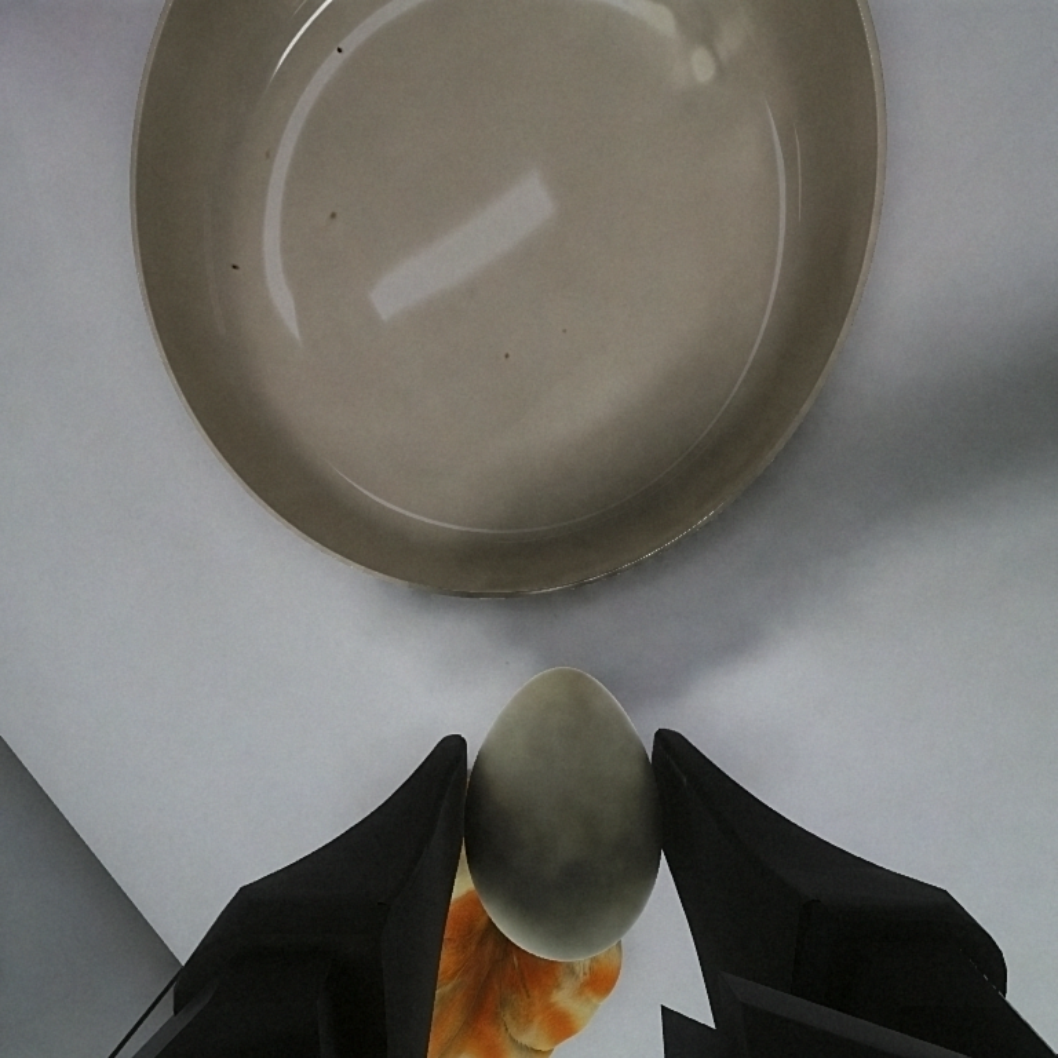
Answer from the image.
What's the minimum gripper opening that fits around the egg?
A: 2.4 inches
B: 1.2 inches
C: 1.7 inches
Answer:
C: 1.7 inches
